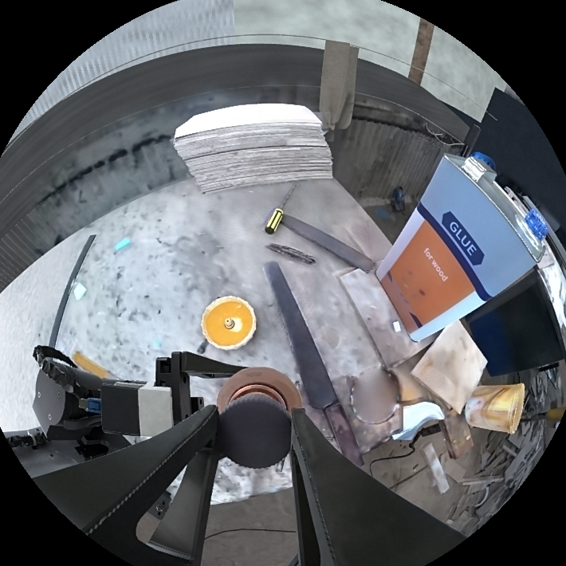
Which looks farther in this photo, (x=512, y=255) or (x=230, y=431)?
(x=512, y=255)

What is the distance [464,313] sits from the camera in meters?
0.231

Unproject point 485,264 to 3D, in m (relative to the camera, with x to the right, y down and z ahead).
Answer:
(0.248, -0.027, 0.178)

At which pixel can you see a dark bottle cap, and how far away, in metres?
(257, 438), 0.062 metres

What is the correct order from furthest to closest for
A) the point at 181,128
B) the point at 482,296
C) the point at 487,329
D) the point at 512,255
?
the point at 487,329
the point at 181,128
the point at 482,296
the point at 512,255

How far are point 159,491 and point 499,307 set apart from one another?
1835mm

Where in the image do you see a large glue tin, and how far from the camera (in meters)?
(439, 282), 0.264 meters

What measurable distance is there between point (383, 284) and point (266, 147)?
0.477 metres

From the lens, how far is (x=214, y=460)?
0.053 m

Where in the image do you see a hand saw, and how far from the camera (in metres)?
(296, 323), 0.388 metres

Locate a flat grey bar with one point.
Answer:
(343, 248)

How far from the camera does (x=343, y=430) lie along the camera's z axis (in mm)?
278

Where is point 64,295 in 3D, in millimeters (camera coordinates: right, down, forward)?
(-657, 27, 401)

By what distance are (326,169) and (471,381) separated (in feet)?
2.310

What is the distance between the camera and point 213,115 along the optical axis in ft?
1.737

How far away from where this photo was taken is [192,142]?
46.0 cm

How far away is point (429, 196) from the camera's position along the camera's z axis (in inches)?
9.26

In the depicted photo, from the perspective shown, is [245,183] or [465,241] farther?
[245,183]

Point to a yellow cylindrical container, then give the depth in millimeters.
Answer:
(480, 408), 223 millimeters

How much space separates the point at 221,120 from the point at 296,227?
0.406 m

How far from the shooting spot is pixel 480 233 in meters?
0.175

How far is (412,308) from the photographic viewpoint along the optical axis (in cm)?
34.0

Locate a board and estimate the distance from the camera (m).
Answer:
(383,338), 0.369 m
